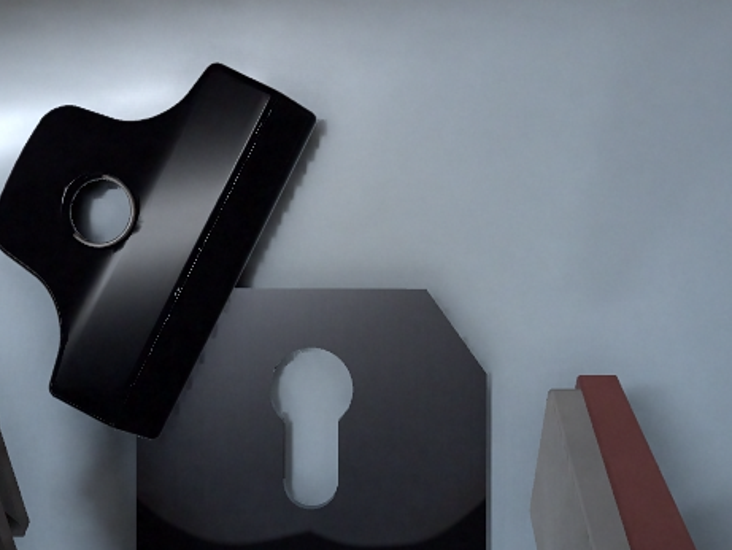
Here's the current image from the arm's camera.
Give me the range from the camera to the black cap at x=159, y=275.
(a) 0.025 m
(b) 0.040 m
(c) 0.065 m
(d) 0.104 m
(d)
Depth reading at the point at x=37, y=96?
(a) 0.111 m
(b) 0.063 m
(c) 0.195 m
(a)
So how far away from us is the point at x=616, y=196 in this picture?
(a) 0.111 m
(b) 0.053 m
(a)
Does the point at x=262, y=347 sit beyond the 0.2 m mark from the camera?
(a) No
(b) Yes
(a)
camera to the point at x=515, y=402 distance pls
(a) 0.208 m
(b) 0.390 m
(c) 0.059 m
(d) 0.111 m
(d)
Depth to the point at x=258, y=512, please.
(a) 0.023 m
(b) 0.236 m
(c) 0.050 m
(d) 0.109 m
(d)
